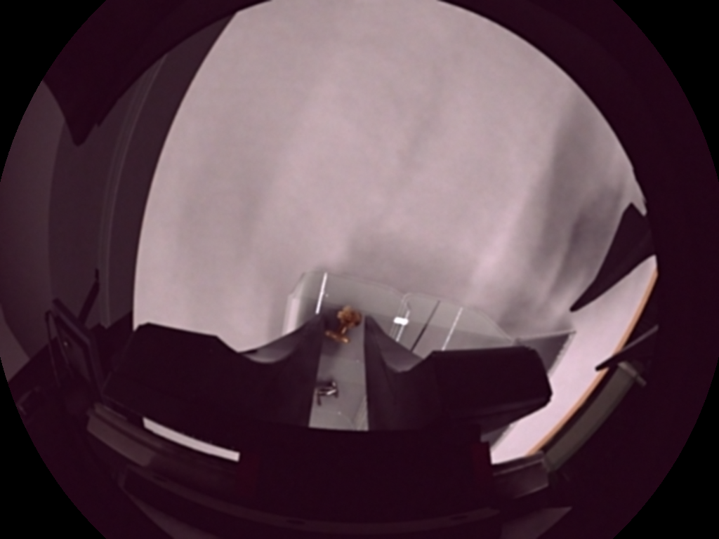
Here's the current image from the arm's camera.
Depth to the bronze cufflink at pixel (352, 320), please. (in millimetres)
The camera is 146 millimetres from the bronze cufflink at pixel (352, 320).
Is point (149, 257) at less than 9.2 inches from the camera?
Yes
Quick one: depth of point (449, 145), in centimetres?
That's 13.3 centimetres.
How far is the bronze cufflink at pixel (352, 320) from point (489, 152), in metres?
My estimate is 0.135 metres.
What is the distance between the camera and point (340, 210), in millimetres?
Roughly 143 millimetres from the viewpoint.
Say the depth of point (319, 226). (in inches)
Approximately 5.7 inches.
